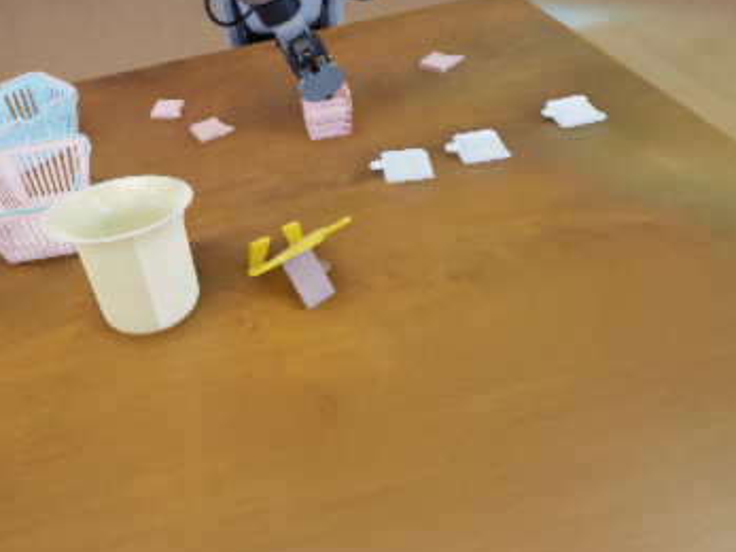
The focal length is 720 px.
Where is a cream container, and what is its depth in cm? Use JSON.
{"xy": [124, 262], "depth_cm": 68.5}
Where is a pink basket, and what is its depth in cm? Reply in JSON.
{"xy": [15, 217], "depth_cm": 80.8}
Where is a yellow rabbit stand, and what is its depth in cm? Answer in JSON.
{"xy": [312, 296], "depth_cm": 74.6}
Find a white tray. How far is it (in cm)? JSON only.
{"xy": [471, 149], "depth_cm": 93.5}
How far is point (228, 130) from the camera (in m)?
1.041
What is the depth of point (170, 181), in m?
0.769
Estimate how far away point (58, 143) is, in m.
0.933
